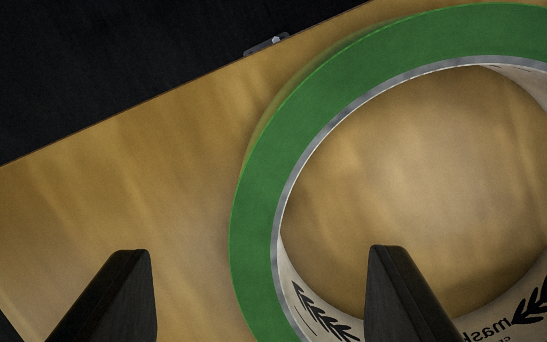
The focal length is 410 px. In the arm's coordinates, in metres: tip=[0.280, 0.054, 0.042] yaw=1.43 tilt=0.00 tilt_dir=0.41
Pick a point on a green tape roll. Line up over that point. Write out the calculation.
Green tape roll: at (337, 94)
Where the gripper would land: (261, 267)
Offset right in the image ≈ 0.015 m
Offset up in the image ≈ 0.036 m
Image right, in the arm's axes = (cos(yaw), sin(yaw)) = (cos(1.43), sin(1.43)) = (0.140, 0.990)
Image up, in the arm's axes = (-sin(yaw), cos(yaw)) = (-0.990, 0.140)
Move = offset right · image right + offset up · image up = 0.015 · (0.140, 0.990) + 0.036 · (-0.990, 0.140) = (-0.034, 0.020) m
New position = tip + move = (0.280, 0.054) + (-0.034, 0.020) = (0.246, 0.074) m
Distance to move = √((-0.034)² + 0.020²) = 0.039 m
Lined up before moving (within 0.02 m)? 0.039 ≥ 0.02, so no
